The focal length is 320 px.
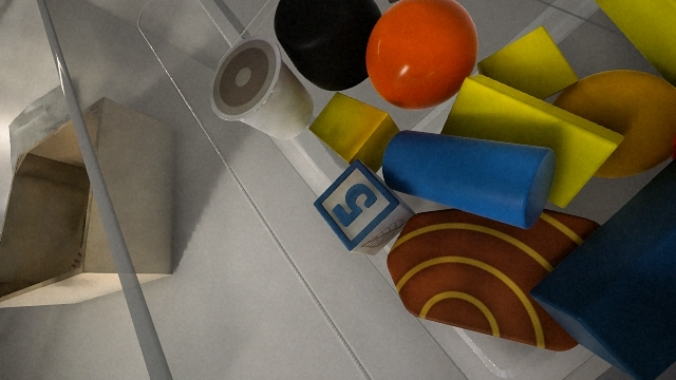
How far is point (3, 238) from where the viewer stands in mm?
260

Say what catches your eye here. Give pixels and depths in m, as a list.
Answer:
- blue cylinder (429, 162): 0.123 m
- block (377, 219): 0.130 m
- toy orange (420, 61): 0.128 m
- coffee pod (245, 68): 0.170 m

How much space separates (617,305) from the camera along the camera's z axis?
3.30 inches

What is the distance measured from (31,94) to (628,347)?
69.5cm

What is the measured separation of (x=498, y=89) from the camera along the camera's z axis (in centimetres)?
12.4

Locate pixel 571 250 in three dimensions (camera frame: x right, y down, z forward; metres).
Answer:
(0.084, 0.022, 0.114)

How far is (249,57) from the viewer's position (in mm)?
171

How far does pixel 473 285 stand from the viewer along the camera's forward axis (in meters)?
0.12

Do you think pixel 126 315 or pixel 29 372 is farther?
pixel 29 372

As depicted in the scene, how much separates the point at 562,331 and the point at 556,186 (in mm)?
51

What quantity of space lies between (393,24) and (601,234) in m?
0.11

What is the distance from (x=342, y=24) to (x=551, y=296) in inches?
5.54

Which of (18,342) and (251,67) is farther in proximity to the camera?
(18,342)

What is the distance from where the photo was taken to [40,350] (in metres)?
0.30

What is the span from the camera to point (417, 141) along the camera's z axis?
131 mm

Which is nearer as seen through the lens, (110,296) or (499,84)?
(499,84)

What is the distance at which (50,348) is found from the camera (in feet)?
0.97

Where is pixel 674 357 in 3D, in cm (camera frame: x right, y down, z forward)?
(8.7, 4.3, 8.2)
